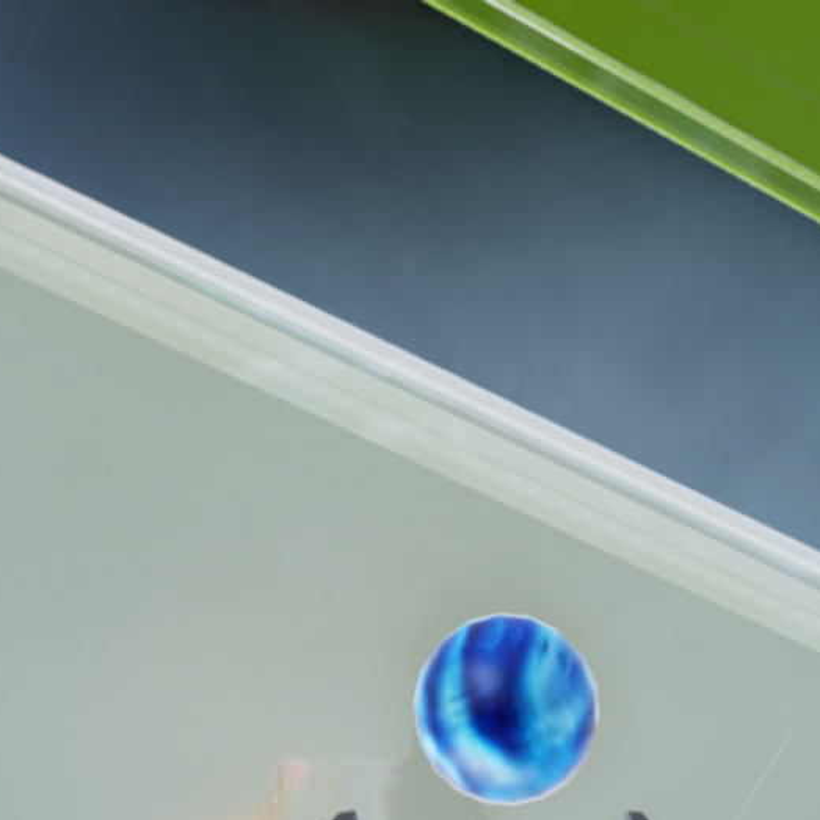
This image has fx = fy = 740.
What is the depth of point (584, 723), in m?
0.105
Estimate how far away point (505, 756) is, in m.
0.102
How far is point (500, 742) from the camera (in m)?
0.101
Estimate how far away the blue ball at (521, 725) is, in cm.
10.6
